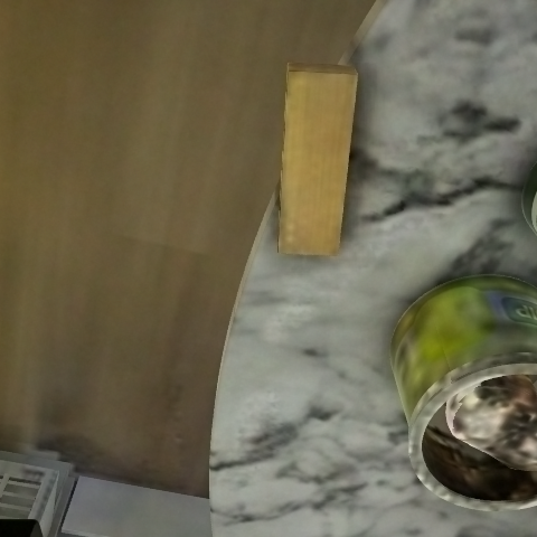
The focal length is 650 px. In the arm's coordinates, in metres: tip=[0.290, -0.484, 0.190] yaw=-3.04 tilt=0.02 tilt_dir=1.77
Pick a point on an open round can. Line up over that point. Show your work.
Open round can: at (514, 382)
Spot straight below the gripper: (287, 185)
Error right in the picture ≈ 0.091 m
Error up in the picture ≈ -0.071 m
Picture right, in the arm's axes = (cos(yaw), sin(yaw)) = (cos(-3.04), sin(-3.04)) = (-0.995, -0.101)
Picture up, in the arm's axes = (-sin(yaw), cos(yaw)) = (0.101, -0.995)
Move = error right × picture right + error up × picture up = 0.091 × (-0.995, -0.101) + (-0.071) × (0.101, -0.995) = (-0.098, 0.061) m
Goal = tip + move = (0.290, -0.484) + (-0.098, 0.061) = (0.192, -0.423) m
Distance to move = √((-0.098)² + 0.061²) = 0.115 m
Lined up before moving (within 0.02 m)? 0.115 ≥ 0.02, so no
